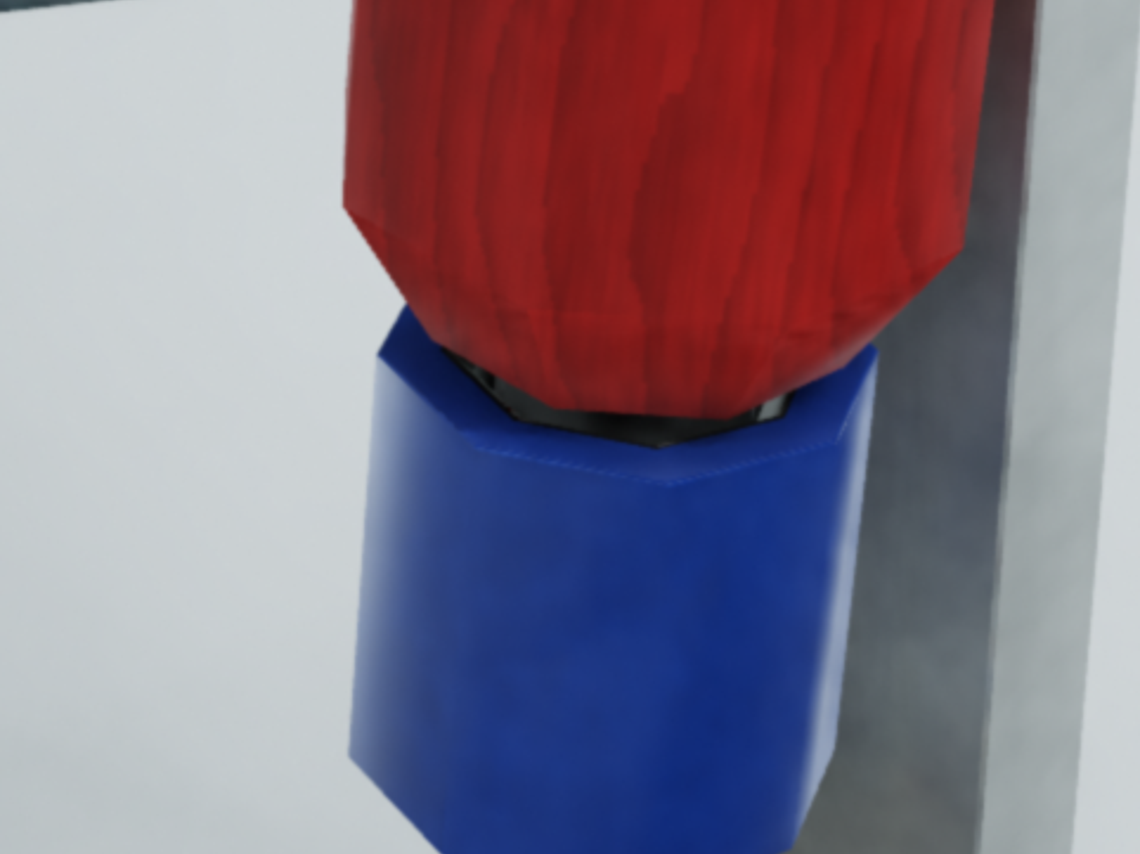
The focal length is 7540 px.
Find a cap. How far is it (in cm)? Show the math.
Pixel: (665, 613)
Endpoints: (357, 608), (846, 650)
Apparent span = sqrt((846 - 357)^2 + (650 - 608)^2) = 491 px
Real span ≈ 3.0 cm
Distance = focal length * real span / apparent span = 7540 * 3.0 / 491 = 46.1 cm
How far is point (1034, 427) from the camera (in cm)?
46.6
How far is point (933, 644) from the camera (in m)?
0.477
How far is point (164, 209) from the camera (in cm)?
60.7
